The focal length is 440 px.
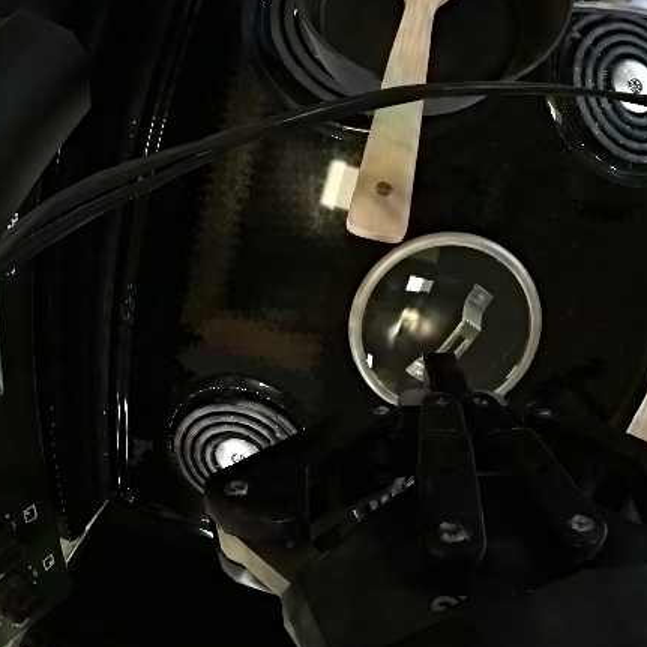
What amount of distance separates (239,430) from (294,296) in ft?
0.485

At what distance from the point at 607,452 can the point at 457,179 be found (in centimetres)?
30.0

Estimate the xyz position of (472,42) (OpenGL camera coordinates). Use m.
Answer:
(0.114, 0.229, -0.295)

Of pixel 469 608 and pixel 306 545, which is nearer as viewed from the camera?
pixel 469 608

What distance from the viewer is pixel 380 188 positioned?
19.0 centimetres

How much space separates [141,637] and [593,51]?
0.748 m

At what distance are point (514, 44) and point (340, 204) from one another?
0.668 ft

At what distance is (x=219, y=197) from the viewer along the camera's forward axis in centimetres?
37.5

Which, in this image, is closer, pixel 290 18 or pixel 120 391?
pixel 290 18

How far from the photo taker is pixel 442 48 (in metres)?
0.300

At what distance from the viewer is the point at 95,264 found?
37.4 cm

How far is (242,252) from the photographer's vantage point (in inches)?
15.33

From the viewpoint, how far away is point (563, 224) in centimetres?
35.0

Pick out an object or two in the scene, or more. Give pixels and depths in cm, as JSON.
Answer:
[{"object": "stove burner coil", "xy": [234, 443], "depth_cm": 44.0}, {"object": "wooden spoon", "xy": [398, 143], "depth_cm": 19.4}]

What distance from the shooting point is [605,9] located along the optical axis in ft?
0.654

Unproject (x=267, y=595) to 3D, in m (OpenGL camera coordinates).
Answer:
(-0.079, -0.349, -0.497)

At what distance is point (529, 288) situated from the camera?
361 mm

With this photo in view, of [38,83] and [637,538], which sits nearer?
[38,83]
